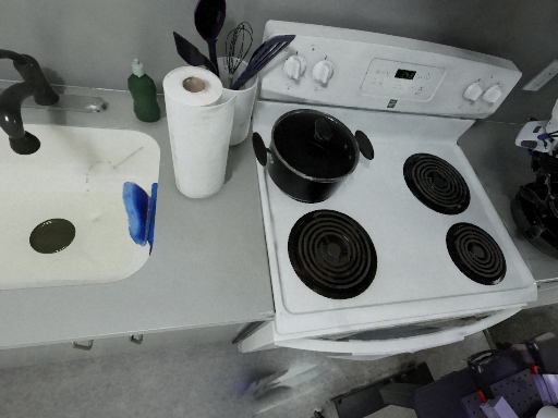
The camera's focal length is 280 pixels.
**Farther one, the white paper towel roll at pixel (207, 133) or the big black pot at pixel (302, 188)? Reply in plain English.**
As for the white paper towel roll at pixel (207, 133) and the big black pot at pixel (302, 188), the farther away is the big black pot.

**Is it the case that pixel (399, 140) is closer to the camera than pixel (86, 216)? Return a boolean.**
False

**Tell which is farther away: pixel (286, 378) or pixel (496, 383). Reply in plain English.**
Looking at pixel (286, 378) and pixel (496, 383), the one further back is pixel (286, 378).

**Find the distance between pixel (480, 49) and the camera. No need to be exact. Reply in plain English.**
Pixel (480, 49) sits 33 in from the camera.

